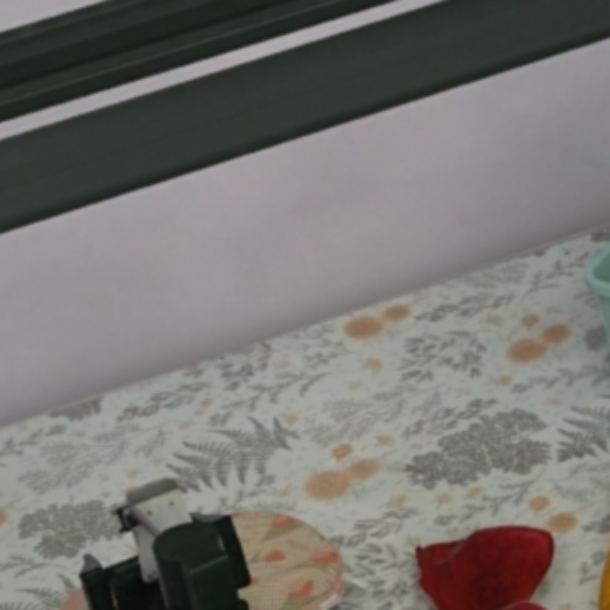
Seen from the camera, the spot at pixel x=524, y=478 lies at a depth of 3.3 metres.
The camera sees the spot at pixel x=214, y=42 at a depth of 2.1 metres.
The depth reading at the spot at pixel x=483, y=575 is 3.1 metres.
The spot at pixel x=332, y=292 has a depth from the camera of 3.6 metres.
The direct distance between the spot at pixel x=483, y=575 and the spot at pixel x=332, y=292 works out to 0.5 metres.
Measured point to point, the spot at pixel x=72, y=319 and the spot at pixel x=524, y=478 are 0.5 metres apart.
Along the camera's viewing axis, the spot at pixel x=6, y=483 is 3.4 metres out.
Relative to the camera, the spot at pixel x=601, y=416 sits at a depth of 3.3 metres.
